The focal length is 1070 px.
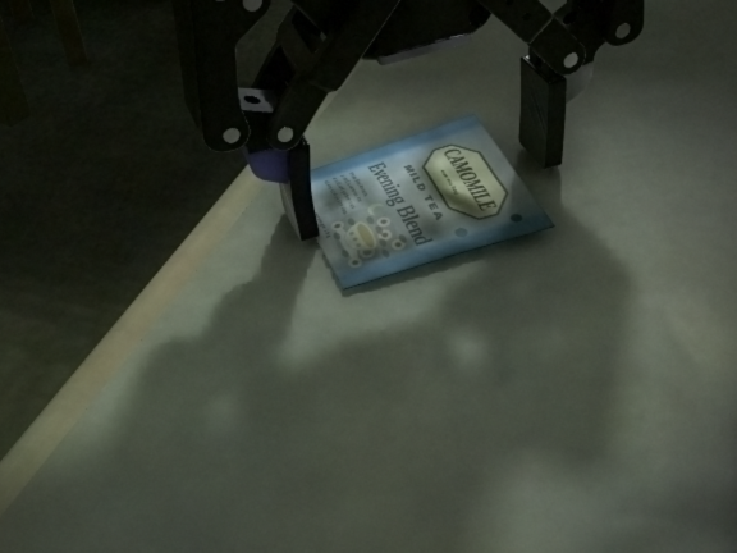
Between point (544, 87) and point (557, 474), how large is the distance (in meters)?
0.141

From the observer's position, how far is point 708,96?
0.421 m

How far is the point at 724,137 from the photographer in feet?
1.311

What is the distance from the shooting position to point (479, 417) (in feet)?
1.003

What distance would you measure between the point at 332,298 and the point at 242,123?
0.209 ft

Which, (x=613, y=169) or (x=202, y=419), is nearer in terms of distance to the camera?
(x=202, y=419)

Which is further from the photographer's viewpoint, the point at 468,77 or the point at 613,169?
the point at 468,77

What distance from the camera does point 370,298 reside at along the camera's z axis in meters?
0.346

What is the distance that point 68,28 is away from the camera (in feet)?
4.503

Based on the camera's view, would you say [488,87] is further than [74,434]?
Yes

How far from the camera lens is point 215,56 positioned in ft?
1.019

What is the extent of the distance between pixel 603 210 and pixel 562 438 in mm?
104

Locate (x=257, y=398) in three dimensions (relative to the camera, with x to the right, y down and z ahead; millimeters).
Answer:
(-33, 36, 316)

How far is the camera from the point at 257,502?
28.8 cm

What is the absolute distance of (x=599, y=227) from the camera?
0.366 m

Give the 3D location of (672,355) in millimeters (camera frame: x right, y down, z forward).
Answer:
(89, 23, 319)

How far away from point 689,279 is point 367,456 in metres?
0.121
